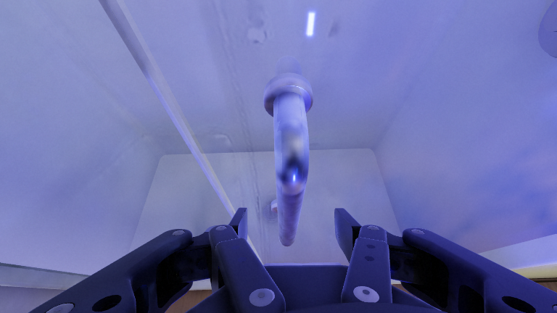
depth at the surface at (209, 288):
1061 mm
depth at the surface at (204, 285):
1066 mm
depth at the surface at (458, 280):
77 mm
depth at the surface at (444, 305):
85 mm
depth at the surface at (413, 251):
95 mm
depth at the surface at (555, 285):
1063 mm
